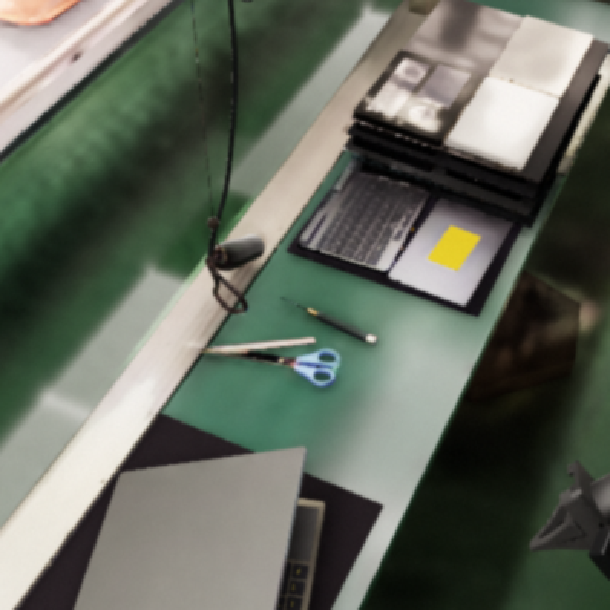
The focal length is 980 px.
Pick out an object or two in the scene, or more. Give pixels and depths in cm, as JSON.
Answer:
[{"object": "laptop keyboard deck", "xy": [348, 229], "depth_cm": 143.7}]

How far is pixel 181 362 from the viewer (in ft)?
4.181

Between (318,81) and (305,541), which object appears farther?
(318,81)

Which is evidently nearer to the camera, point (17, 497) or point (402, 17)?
point (17, 497)

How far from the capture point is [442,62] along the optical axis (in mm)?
1585

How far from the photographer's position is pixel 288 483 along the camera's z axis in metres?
1.018

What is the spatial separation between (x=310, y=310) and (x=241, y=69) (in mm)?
628

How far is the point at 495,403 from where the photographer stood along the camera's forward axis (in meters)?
2.194

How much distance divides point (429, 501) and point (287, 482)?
1064 millimetres

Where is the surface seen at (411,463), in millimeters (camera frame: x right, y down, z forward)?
(129, 192, 1175)

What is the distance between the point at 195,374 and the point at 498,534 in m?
0.958

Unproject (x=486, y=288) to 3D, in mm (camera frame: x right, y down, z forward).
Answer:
(255, -23, 1366)

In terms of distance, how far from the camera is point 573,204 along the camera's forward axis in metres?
2.655

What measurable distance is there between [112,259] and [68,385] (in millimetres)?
235

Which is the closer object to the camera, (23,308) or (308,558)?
(308,558)

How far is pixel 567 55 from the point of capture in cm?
160.1

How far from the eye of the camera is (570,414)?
217.3 centimetres

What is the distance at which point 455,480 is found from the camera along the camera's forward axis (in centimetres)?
205.7
